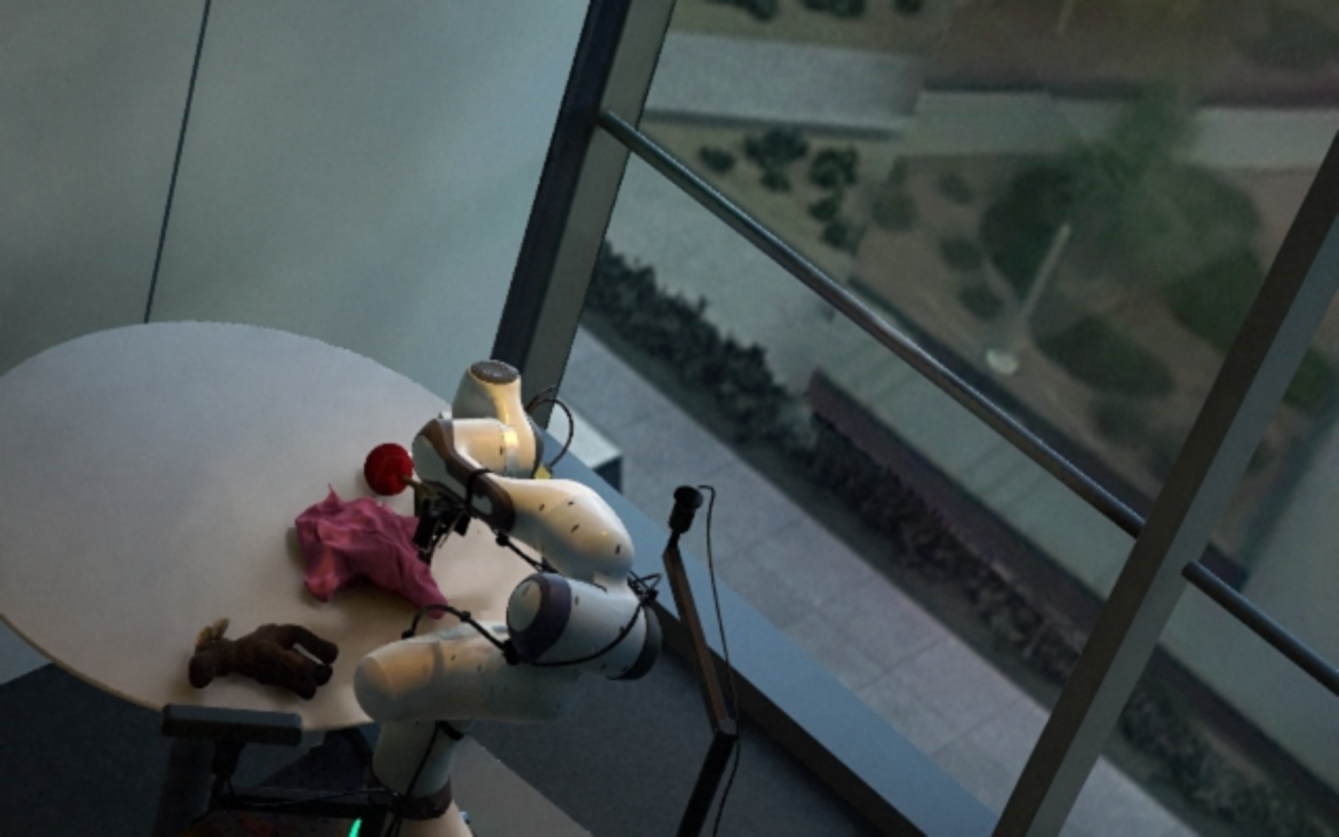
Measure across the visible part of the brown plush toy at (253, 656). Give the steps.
Actual span ≈ 20.1 cm
Edge pixels: (194, 650), (332, 665)
Apparent span = √((332 - 194)² + (665 - 650)²) = 139 px
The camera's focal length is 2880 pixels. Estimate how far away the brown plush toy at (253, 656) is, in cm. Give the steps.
Distance = focal length · actual span / apparent span = 2880 · 20.1 / 139 = 416.5 cm
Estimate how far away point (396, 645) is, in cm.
394.0
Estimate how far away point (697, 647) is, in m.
4.11
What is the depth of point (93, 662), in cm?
407.0
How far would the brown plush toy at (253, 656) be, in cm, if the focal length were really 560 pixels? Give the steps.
Distance = focal length · actual span / apparent span = 560 · 20.1 / 139 = 81.0 cm
